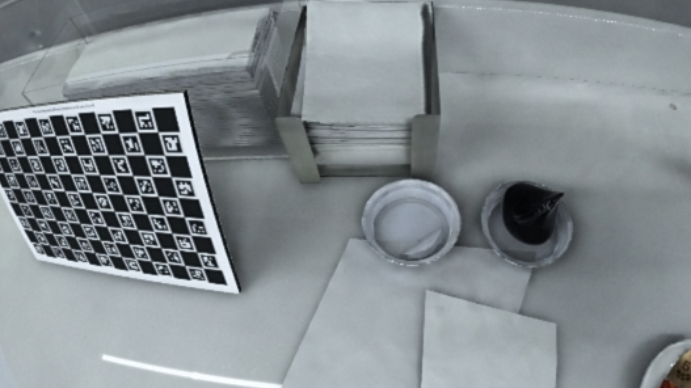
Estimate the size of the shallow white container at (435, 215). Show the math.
Actual span ≈ 9.4 cm
Edges: (362, 222), (461, 222)
Span in the image = 461 - 362 = 99 px
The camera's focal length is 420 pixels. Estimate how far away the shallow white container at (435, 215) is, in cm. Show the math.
Depth = focal length * actual span / span in the image = 420 * 9.4 / 99 = 39.9 cm
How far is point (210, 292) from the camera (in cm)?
38.9
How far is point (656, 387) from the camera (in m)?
0.32
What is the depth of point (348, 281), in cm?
39.0
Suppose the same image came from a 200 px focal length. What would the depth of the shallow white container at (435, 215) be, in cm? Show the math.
Depth = focal length * actual span / span in the image = 200 * 9.4 / 99 = 19.0 cm
